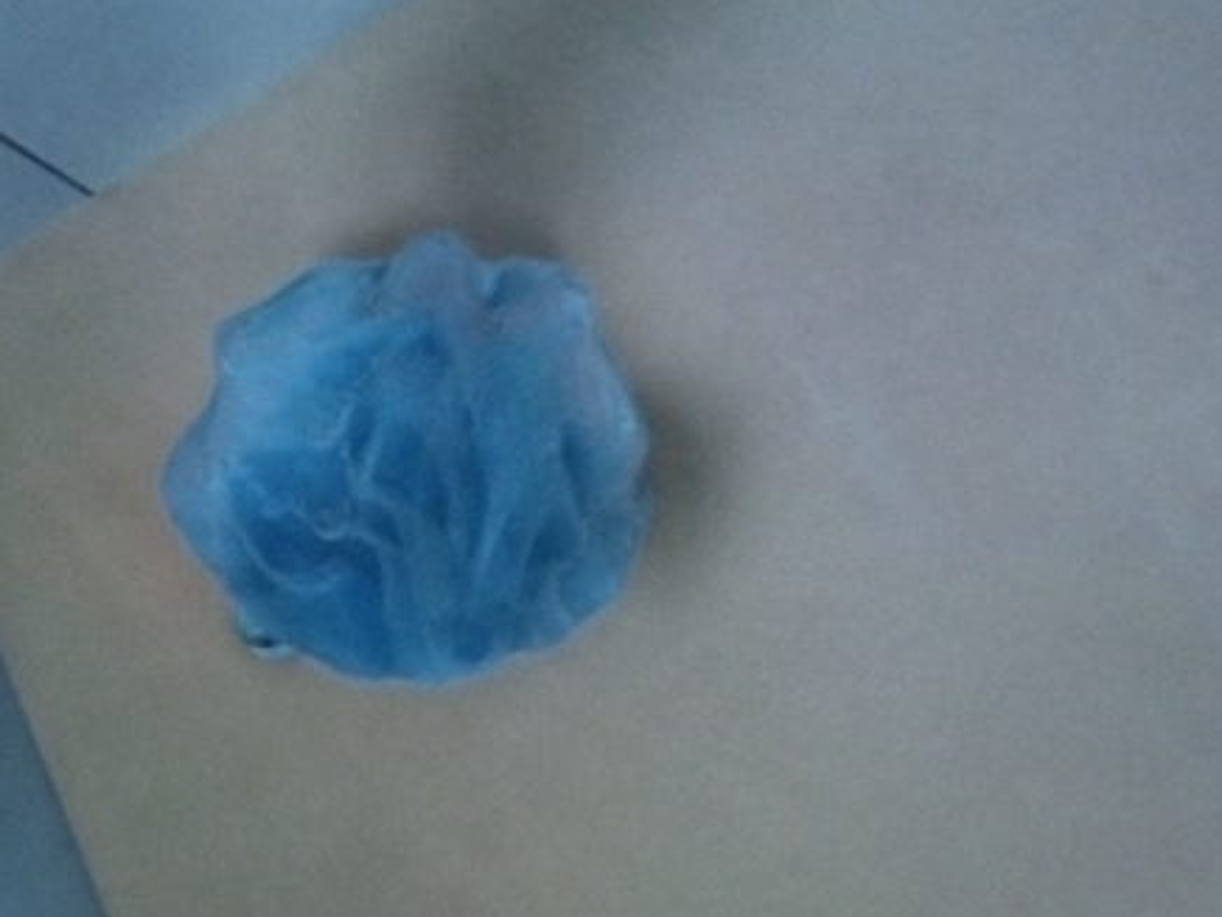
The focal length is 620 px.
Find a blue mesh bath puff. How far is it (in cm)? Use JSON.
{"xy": [362, 402], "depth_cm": 15.6}
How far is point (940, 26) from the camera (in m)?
0.243
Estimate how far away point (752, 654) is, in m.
0.240
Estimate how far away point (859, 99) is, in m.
0.245
